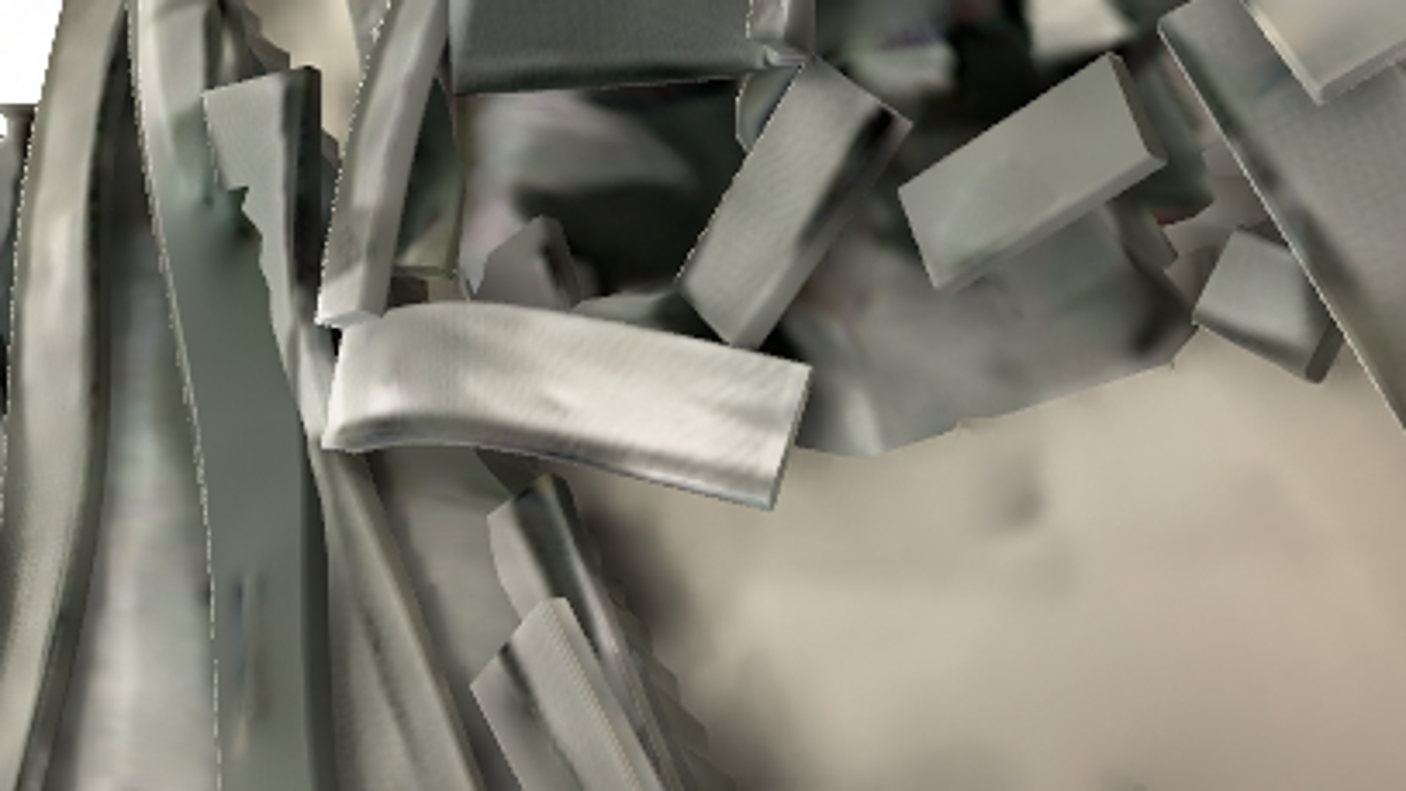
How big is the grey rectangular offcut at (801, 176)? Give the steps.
True span: about 5.3 cm
Opposite edges: (704, 317), (863, 88)
Span in the image = sqrt((863 - 704)^2 + (317 - 88)^2) = 279 px
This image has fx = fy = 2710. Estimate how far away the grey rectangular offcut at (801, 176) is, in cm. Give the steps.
Depth = focal length * true span / span in the image = 2710 * 5.3 / 279 = 51.5 cm
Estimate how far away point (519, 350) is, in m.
0.526
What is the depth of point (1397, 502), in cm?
44.0
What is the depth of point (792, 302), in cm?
52.4
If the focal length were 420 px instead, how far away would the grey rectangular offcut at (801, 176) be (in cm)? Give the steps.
Depth = focal length * true span / span in the image = 420 * 5.3 / 279 = 8.0 cm
